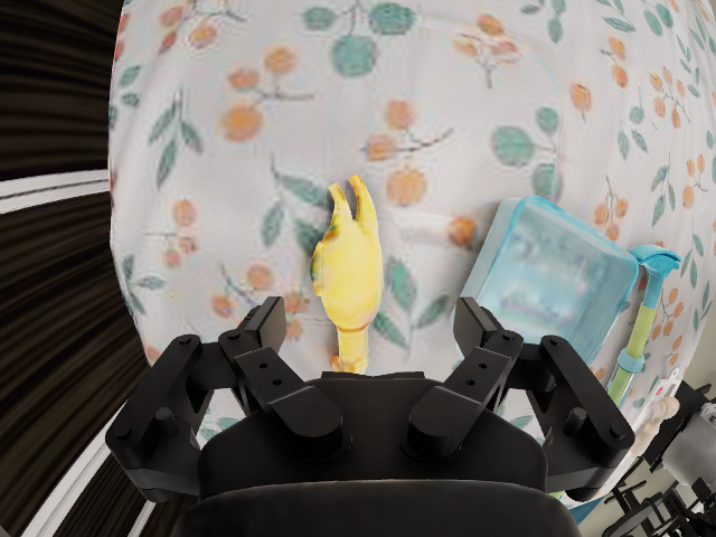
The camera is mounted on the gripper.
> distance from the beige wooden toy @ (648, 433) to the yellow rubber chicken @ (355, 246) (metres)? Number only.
0.500
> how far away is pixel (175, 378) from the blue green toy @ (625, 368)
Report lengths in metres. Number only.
0.369
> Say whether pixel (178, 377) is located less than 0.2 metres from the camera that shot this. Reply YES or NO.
YES
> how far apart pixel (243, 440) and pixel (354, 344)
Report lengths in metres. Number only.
0.152
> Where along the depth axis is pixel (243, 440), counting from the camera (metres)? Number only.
0.061
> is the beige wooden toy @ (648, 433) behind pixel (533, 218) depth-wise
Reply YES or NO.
YES
